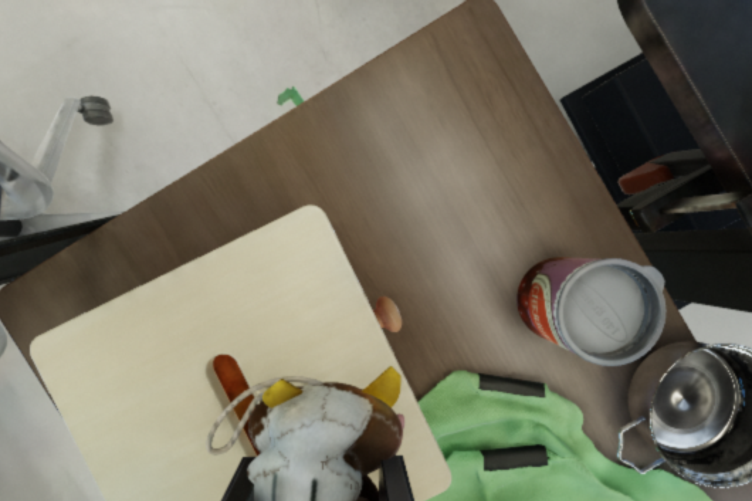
How far above or below the gripper's pointing line is the cherry can at (546, 273) in the wrist camera image, in m?
Answer: Measured in the wrist cam image, the cherry can at (546, 273)'s vertical distance from the end effector's aim line is 0.060 meters up.
In the direction the gripper is pointing, how far off is the steel pot at (681, 413), in m?
Answer: Moving straight along its axis, the tool tip reaches the level of the steel pot at (681, 413) after 0.158 meters.
how far left or right do the fingers have to go to be in line with the steel pot at (681, 413)
Report lengths in m.
Answer: The side-to-side move that centers the gripper on the steel pot at (681, 413) is 0.263 meters to the right.
Find the distance between the cherry can at (546, 273) and the camera. Report lengths in m.
Answer: The range from the camera to the cherry can at (546, 273) is 0.247 meters.
does the tool need to go right to center on the cherry can at (546, 273)
Yes or no?
Answer: Yes.
